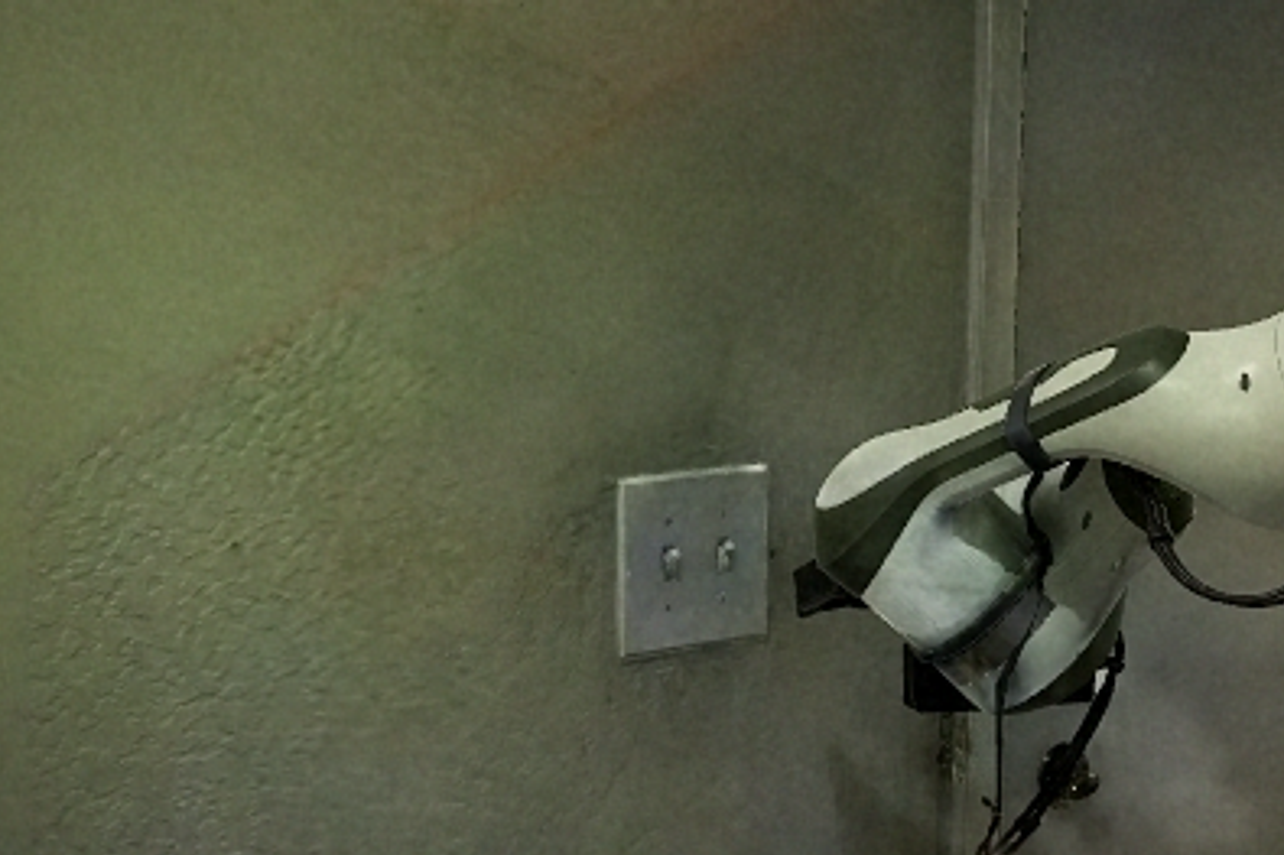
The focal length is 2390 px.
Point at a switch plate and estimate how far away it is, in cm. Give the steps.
Position in the image: (710, 619)
Endpoints: (692, 472), (692, 646)
Size in the image = 646 - 472 = 174 px
True size ~ 12.4 cm
Distance from the camera = focal length * true size / size in the image = 2390 * 12.4 / 174 = 170.3 cm
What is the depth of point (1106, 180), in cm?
185.9
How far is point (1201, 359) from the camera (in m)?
1.207
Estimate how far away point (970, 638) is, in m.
1.320
